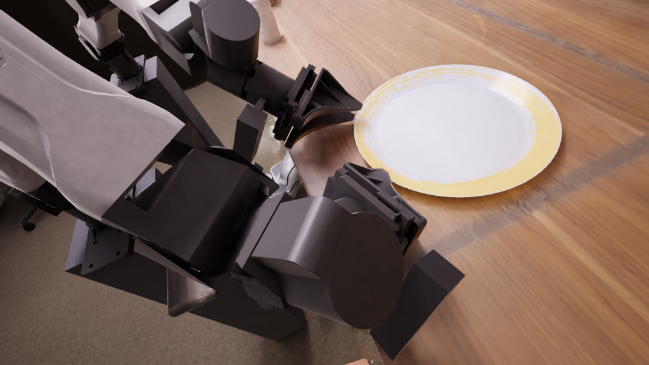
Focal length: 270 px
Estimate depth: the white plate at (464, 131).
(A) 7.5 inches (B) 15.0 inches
(B)
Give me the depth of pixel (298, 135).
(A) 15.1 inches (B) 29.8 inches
(A)
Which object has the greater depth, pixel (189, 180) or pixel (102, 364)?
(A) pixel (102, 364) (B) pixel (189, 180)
(A)
